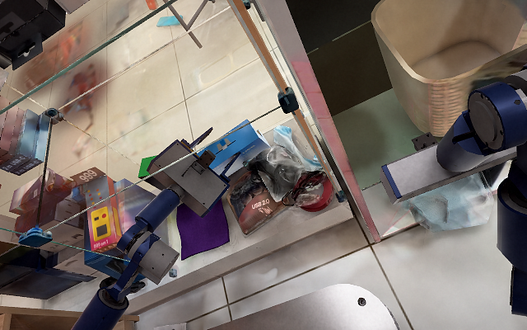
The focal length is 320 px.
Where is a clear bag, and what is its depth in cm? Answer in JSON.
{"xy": [289, 168], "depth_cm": 82.2}
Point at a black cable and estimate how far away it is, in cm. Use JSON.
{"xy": [302, 187], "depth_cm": 80.0}
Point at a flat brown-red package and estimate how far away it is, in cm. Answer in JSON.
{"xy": [257, 209], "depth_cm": 81.7}
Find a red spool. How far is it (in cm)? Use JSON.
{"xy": [325, 195], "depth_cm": 78.7}
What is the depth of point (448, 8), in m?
0.57
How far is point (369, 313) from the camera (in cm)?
48.0
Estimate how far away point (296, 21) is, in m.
0.71
